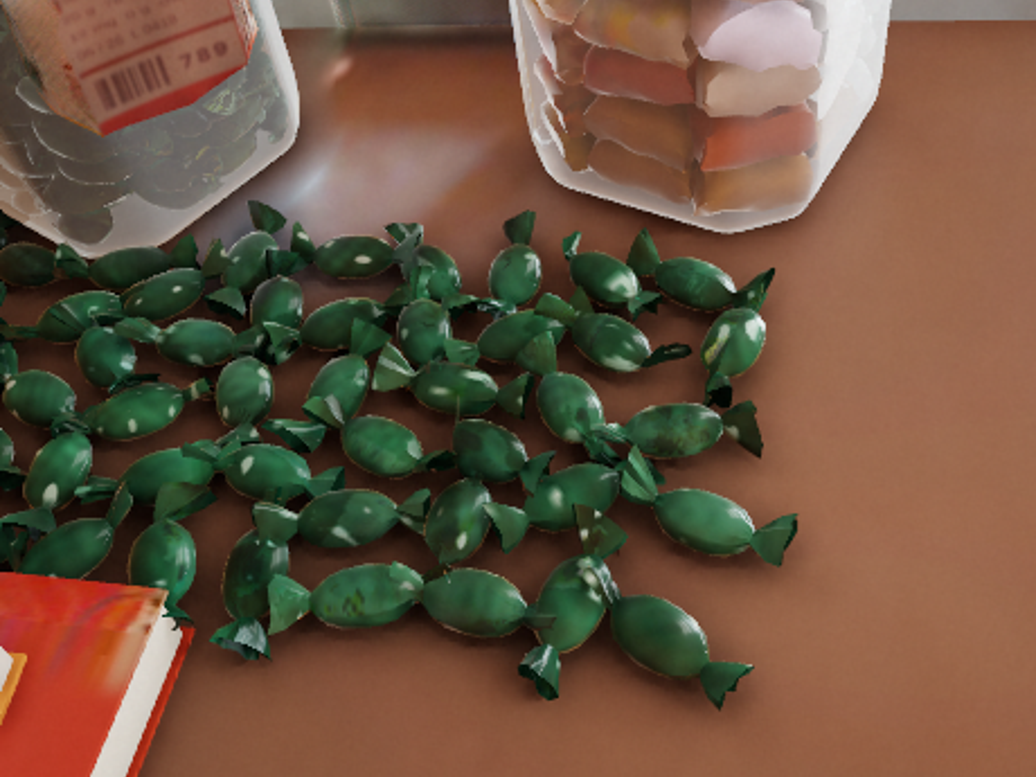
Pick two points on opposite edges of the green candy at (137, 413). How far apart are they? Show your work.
True size: about 1.6 cm
Edges: (126, 390), (148, 434)
Apparent size = sqrt((148 - 126)^2 + (434 - 390)^2) = 49 px
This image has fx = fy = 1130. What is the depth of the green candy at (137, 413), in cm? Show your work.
Depth = focal length * true size / apparent size = 1130 * 1.6 / 49 = 36.9 cm
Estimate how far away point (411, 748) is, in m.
0.271
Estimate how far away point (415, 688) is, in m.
0.281
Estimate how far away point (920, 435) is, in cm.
31.9
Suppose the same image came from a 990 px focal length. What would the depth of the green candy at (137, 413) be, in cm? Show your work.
Depth = focal length * true size / apparent size = 990 * 1.6 / 49 = 32.3 cm
